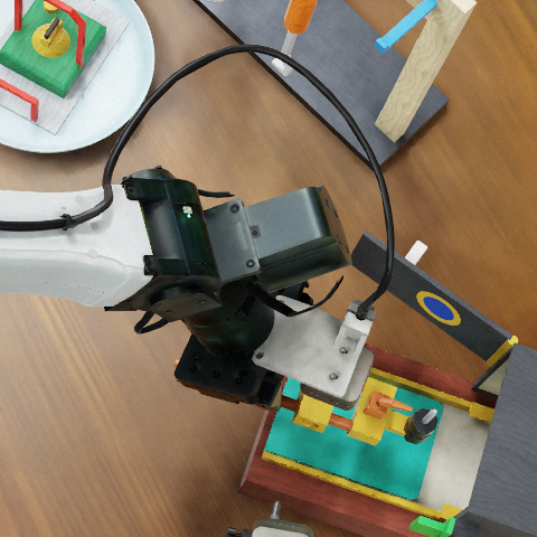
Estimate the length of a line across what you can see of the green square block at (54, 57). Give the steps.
True size ≈ 8.6 cm
Endpoints: (5, 29), (92, 79)
Apparent size = sqrt((92 - 5)^2 + (79 - 29)^2) = 100 px
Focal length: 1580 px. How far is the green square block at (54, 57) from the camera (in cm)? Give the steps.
Depth = focal length * true size / apparent size = 1580 * 8.6 / 100 = 135.9 cm
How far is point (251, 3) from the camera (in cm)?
141.6
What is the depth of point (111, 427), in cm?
127.3
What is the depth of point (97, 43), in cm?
136.3
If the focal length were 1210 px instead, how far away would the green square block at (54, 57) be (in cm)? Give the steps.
Depth = focal length * true size / apparent size = 1210 * 8.6 / 100 = 104.1 cm
